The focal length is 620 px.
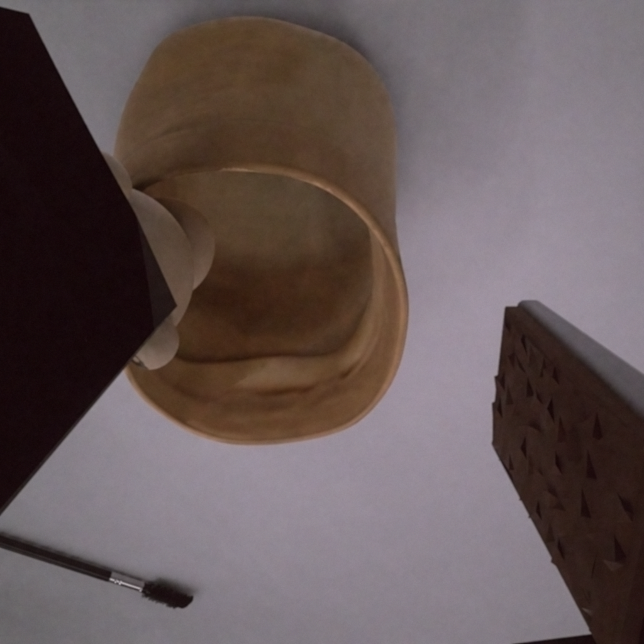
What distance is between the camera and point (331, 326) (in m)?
0.176

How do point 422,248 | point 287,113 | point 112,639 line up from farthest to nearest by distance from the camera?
1. point 112,639
2. point 422,248
3. point 287,113

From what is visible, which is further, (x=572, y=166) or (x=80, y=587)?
(x=80, y=587)

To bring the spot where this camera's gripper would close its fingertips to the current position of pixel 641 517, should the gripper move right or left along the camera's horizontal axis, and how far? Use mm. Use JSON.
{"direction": "right", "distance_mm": 43}

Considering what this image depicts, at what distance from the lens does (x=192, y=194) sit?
18.9 centimetres

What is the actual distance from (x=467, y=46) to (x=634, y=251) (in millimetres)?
93

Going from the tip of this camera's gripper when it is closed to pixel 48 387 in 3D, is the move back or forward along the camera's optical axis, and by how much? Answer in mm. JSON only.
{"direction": "back", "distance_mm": 86}

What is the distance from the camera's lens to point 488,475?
0.290 meters

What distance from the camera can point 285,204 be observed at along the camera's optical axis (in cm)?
19.1

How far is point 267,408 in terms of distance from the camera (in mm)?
159

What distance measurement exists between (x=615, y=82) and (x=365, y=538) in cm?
24.2

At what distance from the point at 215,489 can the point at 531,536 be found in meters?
0.165

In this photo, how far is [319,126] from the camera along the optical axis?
0.125 metres

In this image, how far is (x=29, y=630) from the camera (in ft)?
1.292

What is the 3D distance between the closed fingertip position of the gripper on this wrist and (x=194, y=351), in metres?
0.065

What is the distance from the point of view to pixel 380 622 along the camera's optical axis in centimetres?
38.5

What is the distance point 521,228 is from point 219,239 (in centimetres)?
9.9

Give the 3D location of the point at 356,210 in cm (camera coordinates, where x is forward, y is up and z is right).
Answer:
(11.3, 2.0, 0.6)

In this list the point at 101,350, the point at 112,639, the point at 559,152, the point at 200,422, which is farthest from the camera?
the point at 112,639

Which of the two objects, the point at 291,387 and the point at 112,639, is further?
the point at 112,639

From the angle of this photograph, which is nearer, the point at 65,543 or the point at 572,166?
the point at 572,166

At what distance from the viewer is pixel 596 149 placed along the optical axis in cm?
18.7

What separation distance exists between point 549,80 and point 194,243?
118mm

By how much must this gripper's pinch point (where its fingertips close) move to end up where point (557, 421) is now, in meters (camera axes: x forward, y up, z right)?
(-0.028, -0.003, 0.043)

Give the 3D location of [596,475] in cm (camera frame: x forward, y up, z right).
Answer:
(6.6, -1.6, 2.9)

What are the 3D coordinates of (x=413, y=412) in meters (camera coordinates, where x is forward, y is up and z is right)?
(0.263, -0.038, 0.039)

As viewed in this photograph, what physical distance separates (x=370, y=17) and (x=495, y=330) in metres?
0.120
